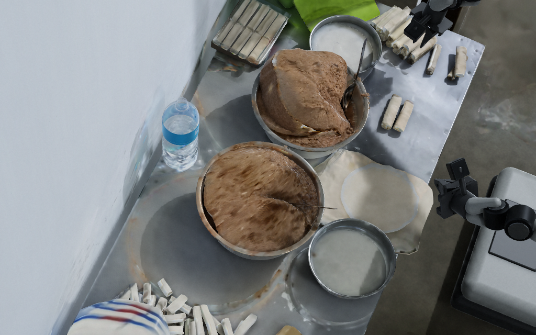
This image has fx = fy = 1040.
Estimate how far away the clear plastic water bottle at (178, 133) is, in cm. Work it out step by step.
True size ≈ 8.6 cm
Edge pixels: (162, 133), (198, 133)
Apparent size = 198 - 162 = 36 px
Depth = focal length * true size / apparent size = 1040 * 8.6 / 36 = 248.4 cm
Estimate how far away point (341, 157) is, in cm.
269.7
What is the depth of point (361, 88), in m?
2.68
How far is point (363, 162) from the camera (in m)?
2.70
